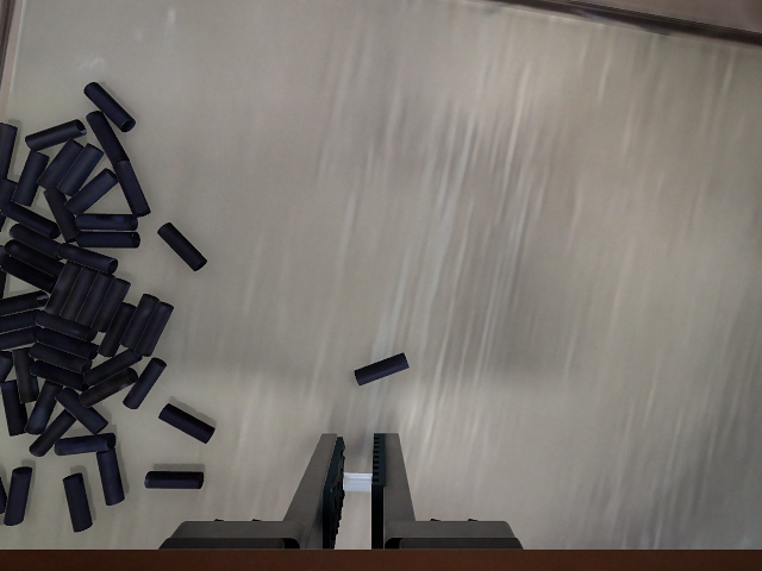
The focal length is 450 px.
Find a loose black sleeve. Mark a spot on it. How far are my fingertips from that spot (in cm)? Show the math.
Where the fingertips would meet: pixel (360, 466), depth ~ 16.5 cm
Loose black sleeve: pixel (192, 253), depth ~ 17.0 cm
Forward = object depth - fingertip depth = 17.0 - 16.5 = 0.5 cm
Right of the fingertips ~ -6.3 cm
Down from the fingertips ~ -7.8 cm
Straight-line distance = sqrt(forward**2 + right**2 + down**2) = sqrt(0.5**2 + (-6.3)**2 + (-7.8)**2) = 10.0 cm
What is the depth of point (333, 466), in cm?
13.8
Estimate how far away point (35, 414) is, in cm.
17.1
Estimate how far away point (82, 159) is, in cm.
16.8
